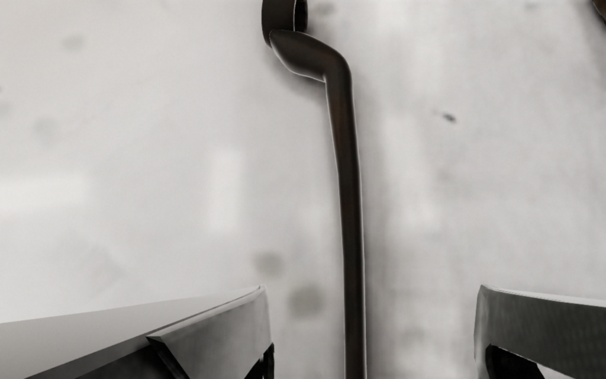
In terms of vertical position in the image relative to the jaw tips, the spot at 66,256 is further up.
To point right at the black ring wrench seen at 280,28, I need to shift 1.9 cm to the left and 6.0 cm up.
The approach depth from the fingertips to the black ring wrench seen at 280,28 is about 7.3 cm.
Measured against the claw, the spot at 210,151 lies left.
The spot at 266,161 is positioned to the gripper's left.
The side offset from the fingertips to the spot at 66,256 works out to 8.4 cm to the left.
